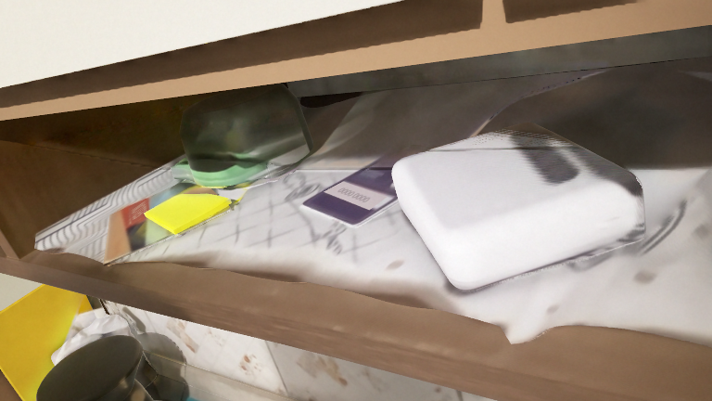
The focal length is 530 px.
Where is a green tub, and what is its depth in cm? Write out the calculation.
Position in the image: (244, 123)
Edge pixels: (183, 147), (306, 122)
Size in the image = sqrt((306 - 183)**2 + (147 - 122)**2) = 126 px
Actual size ~ 8.1 cm
Depth = focal length * actual size / size in the image = 530 * 8.1 / 126 = 34.1 cm
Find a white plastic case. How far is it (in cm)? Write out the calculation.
Position in the image: (476, 215)
Edge pixels: (416, 229), (626, 169)
Size in the image = sqrt((626 - 416)**2 + (229 - 169)**2) = 218 px
Actual size ~ 7.6 cm
Depth = focal length * actual size / size in the image = 530 * 7.6 / 218 = 18.5 cm
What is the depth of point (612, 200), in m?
0.173
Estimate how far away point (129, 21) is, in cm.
14.4
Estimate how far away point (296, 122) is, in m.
0.342
